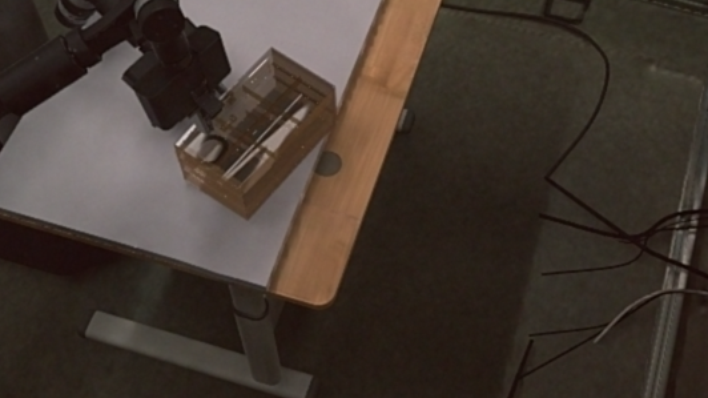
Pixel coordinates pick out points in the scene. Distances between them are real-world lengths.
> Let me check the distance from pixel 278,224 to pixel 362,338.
Roughly 0.61 meters.
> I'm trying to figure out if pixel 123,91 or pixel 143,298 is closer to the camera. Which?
It looks like pixel 123,91 is nearer.
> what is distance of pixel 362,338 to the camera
Somewhere near 2.06 meters.
